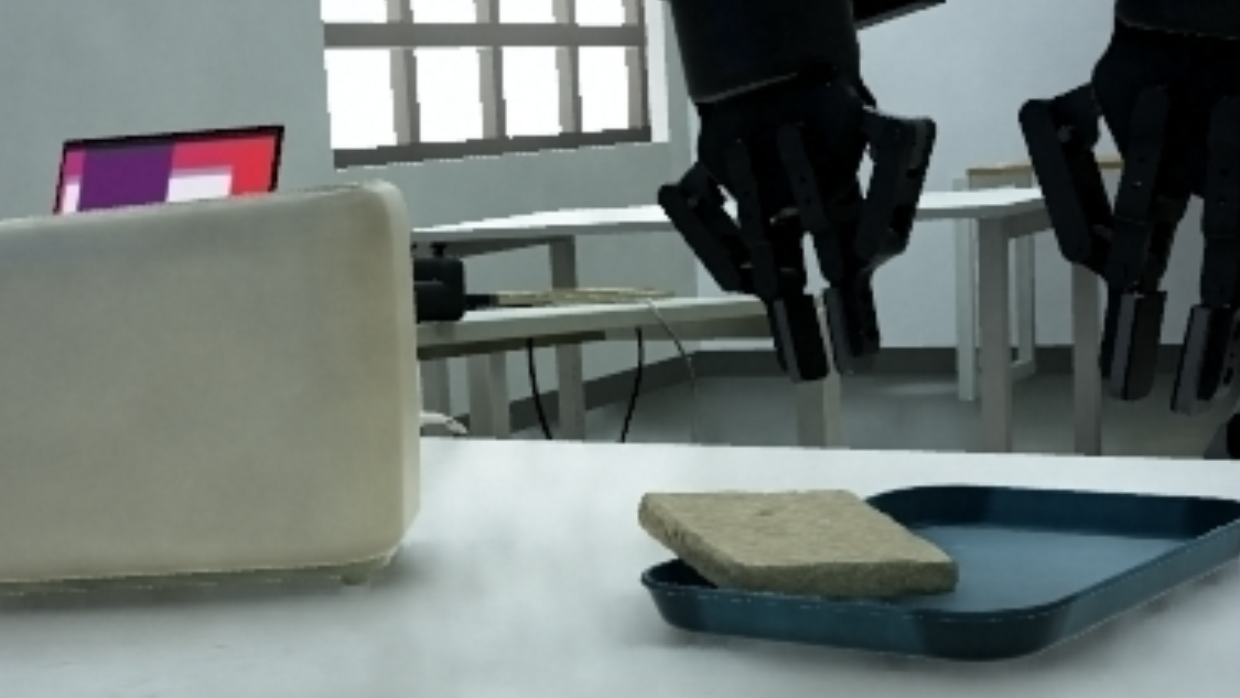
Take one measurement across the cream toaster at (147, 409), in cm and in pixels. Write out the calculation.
True size: about 16.3 cm
Endpoints: (127, 205), (165, 584)
Size in pixels = sqrt((165 - 127)^2 + (584 - 205)^2) = 381 px
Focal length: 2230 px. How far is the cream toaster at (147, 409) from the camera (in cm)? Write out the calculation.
Depth = focal length * true size / size in pixels = 2230 * 16.3 / 381 = 95.4 cm
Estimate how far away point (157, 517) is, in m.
0.953
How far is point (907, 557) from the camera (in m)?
0.846
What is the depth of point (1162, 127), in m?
0.741
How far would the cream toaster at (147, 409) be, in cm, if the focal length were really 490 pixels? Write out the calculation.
Depth = focal length * true size / size in pixels = 490 * 16.3 / 381 = 21.0 cm
